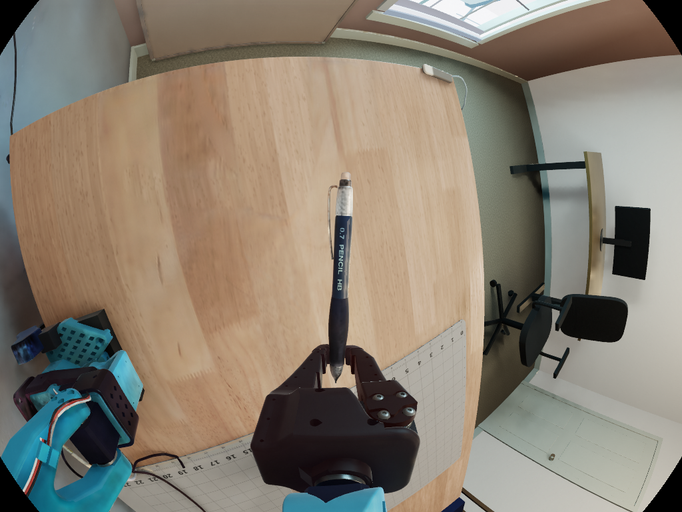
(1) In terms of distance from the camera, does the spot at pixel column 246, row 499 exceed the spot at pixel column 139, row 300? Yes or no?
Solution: Yes
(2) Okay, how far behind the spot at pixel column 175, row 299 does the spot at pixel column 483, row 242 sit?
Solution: 1590 mm
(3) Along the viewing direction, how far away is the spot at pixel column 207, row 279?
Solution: 243 mm
